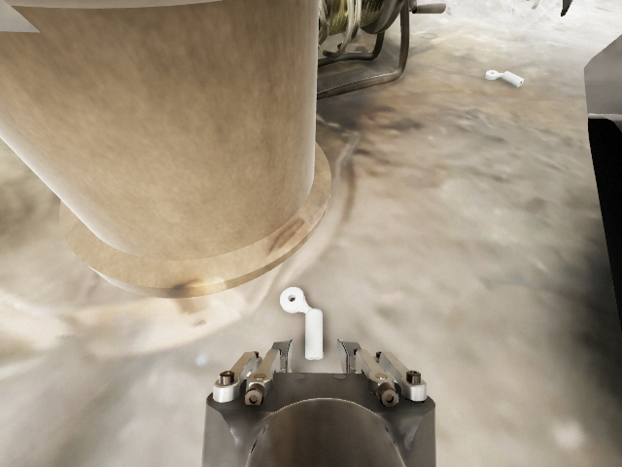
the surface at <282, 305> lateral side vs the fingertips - left
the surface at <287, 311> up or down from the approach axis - up
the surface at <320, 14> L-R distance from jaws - right: 10 millimeters
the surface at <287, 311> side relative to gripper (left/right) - left
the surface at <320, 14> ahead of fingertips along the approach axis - 120 millimeters
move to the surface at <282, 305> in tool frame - left: 29 millimeters, up: 28 millimeters and forward: 17 millimeters
